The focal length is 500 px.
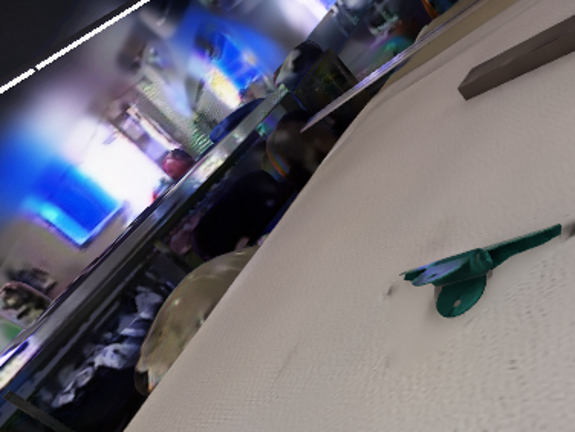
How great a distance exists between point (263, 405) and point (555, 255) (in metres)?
0.272

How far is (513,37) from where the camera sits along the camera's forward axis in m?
0.672

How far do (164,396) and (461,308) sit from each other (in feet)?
1.477

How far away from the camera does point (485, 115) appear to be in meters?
0.536

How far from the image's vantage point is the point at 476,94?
602 millimetres

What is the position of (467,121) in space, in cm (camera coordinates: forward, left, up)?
(56.4, -21.4, 11.1)

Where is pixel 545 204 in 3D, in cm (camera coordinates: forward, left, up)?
(33.2, -18.5, 0.9)

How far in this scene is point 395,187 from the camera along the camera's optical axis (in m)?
0.580

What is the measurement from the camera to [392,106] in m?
0.898

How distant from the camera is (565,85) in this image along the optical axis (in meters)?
0.445

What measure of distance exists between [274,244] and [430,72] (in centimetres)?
42.0

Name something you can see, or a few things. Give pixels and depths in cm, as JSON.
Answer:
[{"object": "green clip", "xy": [459, 276], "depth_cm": 32.7}]

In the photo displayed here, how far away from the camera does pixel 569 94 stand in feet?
1.392

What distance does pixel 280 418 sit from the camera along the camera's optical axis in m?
0.392
